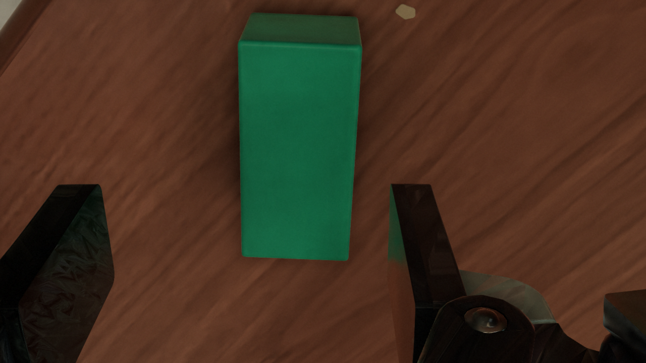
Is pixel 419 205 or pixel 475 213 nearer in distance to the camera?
pixel 419 205

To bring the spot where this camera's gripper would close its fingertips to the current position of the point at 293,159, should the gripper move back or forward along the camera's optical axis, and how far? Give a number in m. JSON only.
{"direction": "forward", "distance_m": 0.040}

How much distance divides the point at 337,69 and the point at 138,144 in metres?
0.073

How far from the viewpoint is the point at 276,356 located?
0.774ft

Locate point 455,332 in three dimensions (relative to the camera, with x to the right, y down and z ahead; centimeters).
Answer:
(1.5, 1.8, 7.9)

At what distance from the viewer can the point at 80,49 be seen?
188mm

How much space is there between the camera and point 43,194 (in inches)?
8.21

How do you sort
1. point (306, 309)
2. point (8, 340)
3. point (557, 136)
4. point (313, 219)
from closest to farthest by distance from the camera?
point (8, 340) < point (313, 219) < point (557, 136) < point (306, 309)

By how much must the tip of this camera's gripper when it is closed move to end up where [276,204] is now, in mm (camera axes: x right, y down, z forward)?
(2, -2, 45)

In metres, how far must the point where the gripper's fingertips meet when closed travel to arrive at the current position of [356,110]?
0.047

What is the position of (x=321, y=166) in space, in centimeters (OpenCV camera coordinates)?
(0.0, -0.4, 17.0)

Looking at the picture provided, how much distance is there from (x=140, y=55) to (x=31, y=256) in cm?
10.1

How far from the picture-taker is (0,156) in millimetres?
203

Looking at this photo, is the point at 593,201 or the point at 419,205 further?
the point at 593,201

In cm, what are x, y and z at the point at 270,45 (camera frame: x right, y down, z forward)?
(-1.2, -3.2, 15.7)

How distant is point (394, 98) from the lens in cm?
19.4

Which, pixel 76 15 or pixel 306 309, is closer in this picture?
pixel 76 15

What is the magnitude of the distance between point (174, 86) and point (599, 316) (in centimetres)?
15.7

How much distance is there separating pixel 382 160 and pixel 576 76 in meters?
0.060

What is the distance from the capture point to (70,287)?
108 millimetres

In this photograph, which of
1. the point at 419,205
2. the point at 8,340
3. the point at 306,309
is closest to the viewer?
the point at 8,340

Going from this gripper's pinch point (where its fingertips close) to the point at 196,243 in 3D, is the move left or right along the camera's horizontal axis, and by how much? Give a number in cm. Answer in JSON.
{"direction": "left", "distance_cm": 2.6}

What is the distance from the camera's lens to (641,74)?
0.623ft

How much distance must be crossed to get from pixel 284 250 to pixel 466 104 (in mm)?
67

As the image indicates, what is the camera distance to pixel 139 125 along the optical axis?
198 mm

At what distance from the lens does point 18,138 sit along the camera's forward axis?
200 millimetres

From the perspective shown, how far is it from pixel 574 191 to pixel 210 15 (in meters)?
0.120
